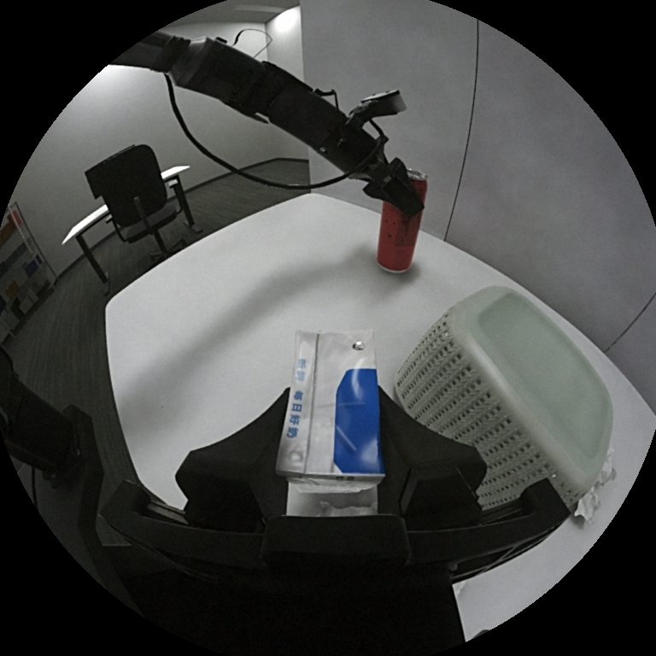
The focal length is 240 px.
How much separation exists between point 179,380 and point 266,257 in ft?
0.79

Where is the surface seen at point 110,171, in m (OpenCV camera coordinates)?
(-1.404, -1.012, 0.810)

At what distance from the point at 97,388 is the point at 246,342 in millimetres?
1643

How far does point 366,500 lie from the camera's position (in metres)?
0.16

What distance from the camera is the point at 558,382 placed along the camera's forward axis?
0.346ft

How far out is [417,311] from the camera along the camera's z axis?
0.948 feet

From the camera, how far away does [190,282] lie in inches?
13.86

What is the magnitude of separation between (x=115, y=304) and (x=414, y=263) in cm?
56.6

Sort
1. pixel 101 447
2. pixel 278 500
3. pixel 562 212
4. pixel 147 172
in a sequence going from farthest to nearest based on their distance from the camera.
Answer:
pixel 147 172, pixel 101 447, pixel 562 212, pixel 278 500

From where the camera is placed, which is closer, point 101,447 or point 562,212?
point 562,212

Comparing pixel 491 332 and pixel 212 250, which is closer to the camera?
pixel 491 332

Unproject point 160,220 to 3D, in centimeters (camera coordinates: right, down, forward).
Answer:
(-127.3, -81.3, 134.8)

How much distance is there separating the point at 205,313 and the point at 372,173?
27.3 centimetres

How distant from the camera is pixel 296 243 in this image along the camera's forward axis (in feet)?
1.32

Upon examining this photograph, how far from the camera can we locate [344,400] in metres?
0.09

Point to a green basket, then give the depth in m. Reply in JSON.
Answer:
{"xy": [525, 390], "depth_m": 0.102}

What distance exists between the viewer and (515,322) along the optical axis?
0.14 metres

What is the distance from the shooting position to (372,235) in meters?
0.41
